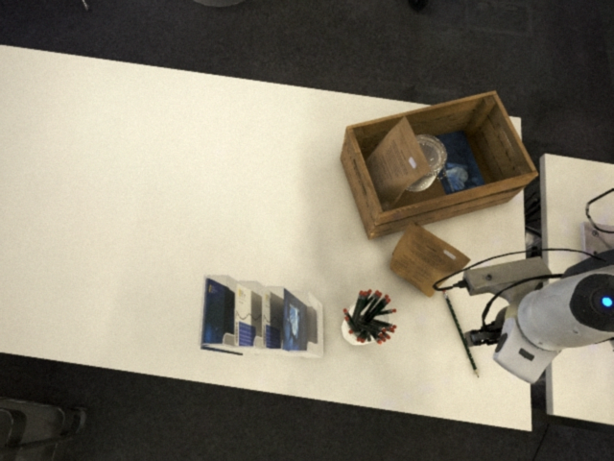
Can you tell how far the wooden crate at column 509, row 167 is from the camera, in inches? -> 38.8 in.
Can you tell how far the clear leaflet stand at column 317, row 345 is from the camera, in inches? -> 33.5 in.
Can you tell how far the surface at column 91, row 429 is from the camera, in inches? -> 59.0 in.
